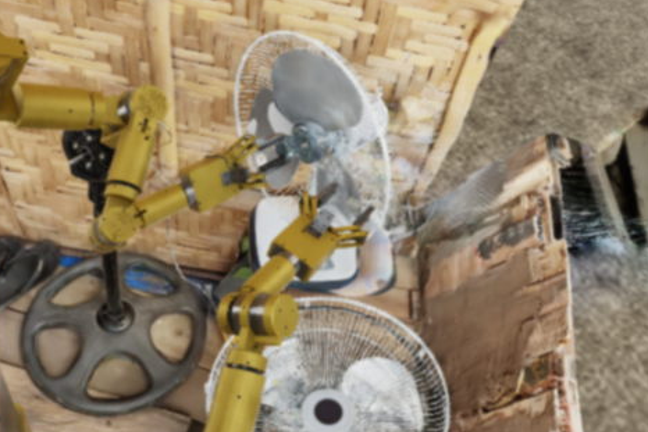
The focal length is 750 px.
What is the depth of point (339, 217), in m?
1.63
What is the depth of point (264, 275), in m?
1.16
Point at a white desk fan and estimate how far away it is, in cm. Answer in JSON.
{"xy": [349, 136], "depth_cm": 159.2}
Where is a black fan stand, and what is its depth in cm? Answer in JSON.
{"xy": [124, 324], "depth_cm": 218.4}
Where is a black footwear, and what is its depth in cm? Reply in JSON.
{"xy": [25, 260], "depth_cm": 229.2}
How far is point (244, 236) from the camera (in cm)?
222.9
